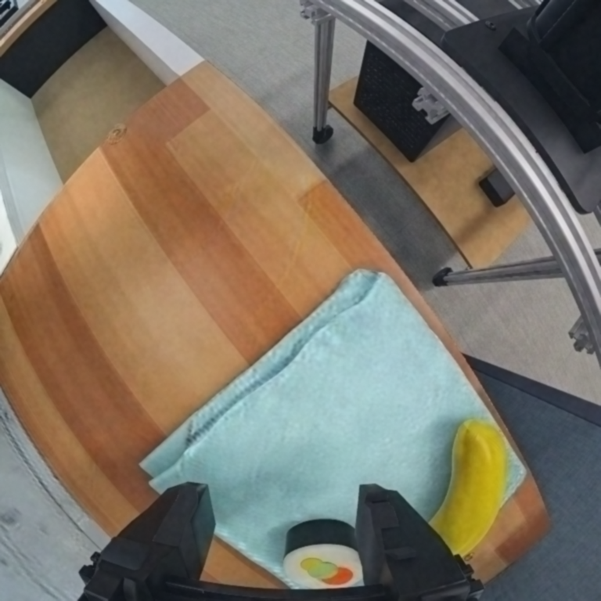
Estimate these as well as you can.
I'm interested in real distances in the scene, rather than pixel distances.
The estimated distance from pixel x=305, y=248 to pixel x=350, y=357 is 2 inches.
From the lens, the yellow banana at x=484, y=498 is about 3 inches away.
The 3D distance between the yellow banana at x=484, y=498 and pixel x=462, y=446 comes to 1 inch.
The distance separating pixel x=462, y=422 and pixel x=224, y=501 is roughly 5 inches.
